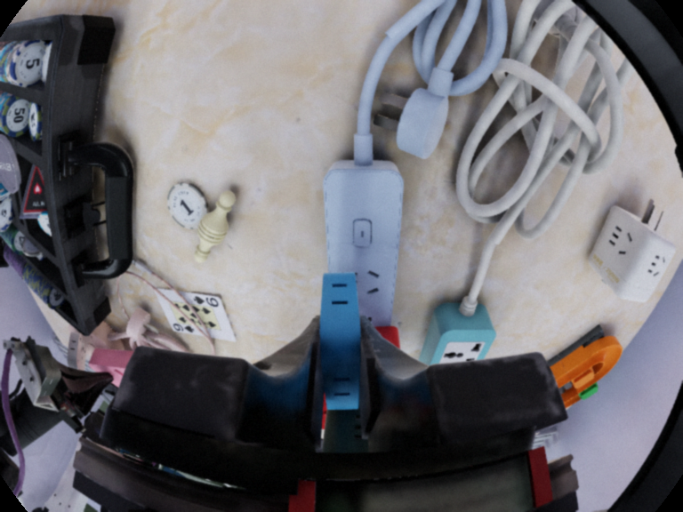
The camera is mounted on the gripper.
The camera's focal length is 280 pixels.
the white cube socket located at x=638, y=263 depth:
12.0 cm
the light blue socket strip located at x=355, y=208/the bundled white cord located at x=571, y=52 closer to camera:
the bundled white cord
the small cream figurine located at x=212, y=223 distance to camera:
17.9 cm
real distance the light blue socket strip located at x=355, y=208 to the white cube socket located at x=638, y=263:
21.3 cm
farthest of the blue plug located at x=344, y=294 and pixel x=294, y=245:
pixel x=294, y=245
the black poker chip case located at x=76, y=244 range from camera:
17.8 cm
